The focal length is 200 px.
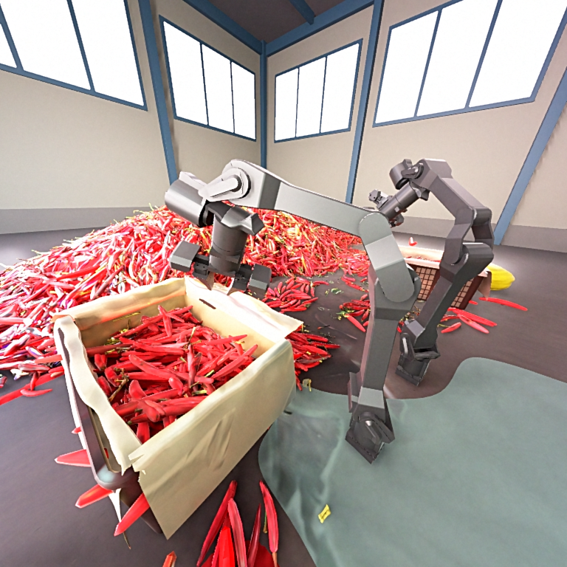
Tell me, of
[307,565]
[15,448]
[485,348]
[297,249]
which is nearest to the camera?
[307,565]

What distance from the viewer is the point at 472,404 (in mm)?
536

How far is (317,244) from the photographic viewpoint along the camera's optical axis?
148.6 cm

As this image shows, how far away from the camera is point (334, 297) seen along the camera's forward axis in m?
1.08

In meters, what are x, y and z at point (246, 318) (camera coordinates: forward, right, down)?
(0.496, -0.092, 0.086)

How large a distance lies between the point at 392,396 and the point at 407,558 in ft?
0.97

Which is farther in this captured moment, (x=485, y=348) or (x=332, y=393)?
(x=485, y=348)

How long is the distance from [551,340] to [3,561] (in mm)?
1566

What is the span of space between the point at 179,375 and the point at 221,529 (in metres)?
0.25

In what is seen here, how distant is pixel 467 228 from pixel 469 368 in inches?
19.98

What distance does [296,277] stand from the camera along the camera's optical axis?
1289mm

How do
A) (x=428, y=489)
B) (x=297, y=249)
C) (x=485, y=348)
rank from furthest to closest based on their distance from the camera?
(x=297, y=249), (x=485, y=348), (x=428, y=489)

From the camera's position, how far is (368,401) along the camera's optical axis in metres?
0.36

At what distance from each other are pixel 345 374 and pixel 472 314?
81.9cm

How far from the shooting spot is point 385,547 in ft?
1.02

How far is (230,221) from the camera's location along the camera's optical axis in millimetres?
293

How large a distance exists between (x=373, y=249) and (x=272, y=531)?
17.61 inches

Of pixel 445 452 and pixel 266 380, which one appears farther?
pixel 445 452

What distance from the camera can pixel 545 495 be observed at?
0.37m

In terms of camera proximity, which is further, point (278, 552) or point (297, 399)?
point (297, 399)

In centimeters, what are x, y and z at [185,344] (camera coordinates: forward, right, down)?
(50.6, -24.5, 15.3)

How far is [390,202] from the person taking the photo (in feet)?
2.04

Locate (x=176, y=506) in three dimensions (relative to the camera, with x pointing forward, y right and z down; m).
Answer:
(0.261, -0.139, 0.288)
